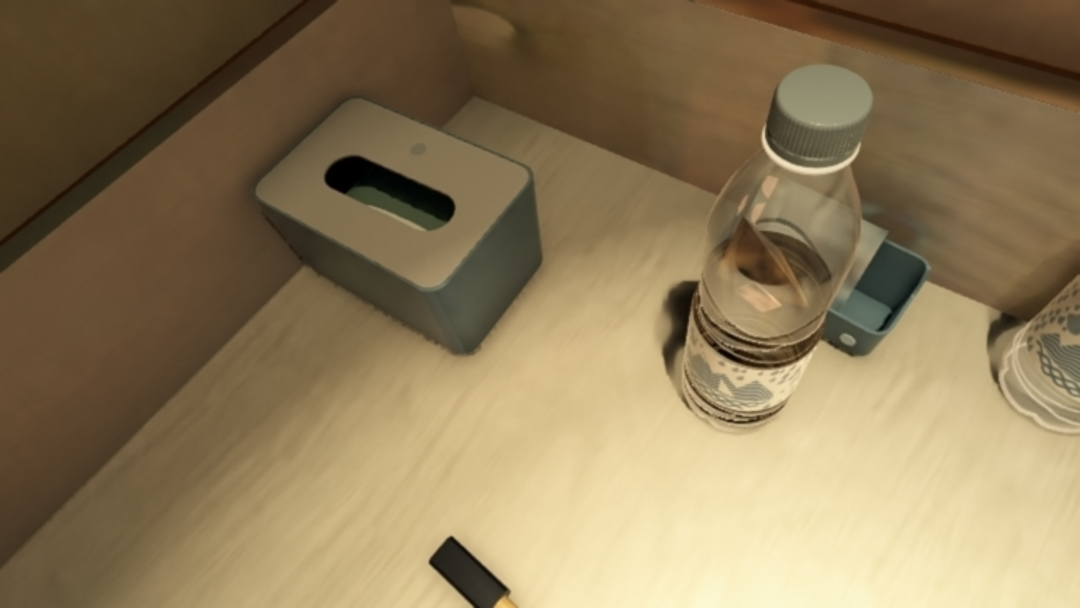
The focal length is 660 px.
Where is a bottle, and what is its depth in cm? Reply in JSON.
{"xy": [738, 368], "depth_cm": 31.7}
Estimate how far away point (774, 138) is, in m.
0.222
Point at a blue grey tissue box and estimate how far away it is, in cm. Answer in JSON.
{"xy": [492, 292], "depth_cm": 41.8}
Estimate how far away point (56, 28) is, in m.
0.317
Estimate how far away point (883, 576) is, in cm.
34.4
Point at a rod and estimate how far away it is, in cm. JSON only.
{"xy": [449, 562], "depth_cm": 36.0}
